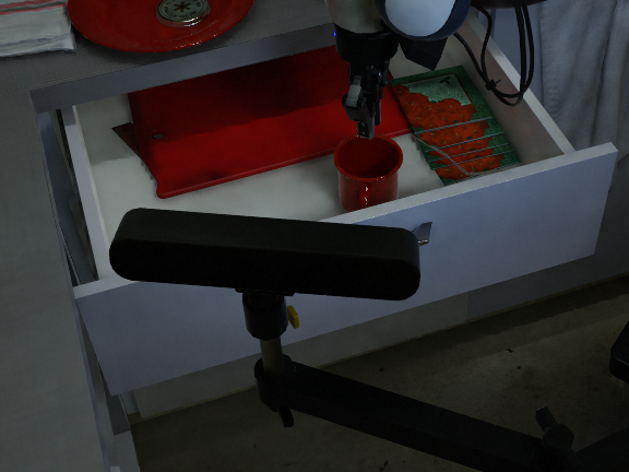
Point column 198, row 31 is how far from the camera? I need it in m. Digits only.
1.34
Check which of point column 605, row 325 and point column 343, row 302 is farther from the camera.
point column 605, row 325
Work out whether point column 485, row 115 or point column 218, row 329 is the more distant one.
point column 485, row 115
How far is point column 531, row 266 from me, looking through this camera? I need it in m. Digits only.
1.32
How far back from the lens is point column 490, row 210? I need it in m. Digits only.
1.21
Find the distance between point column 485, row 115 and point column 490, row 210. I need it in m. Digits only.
0.28
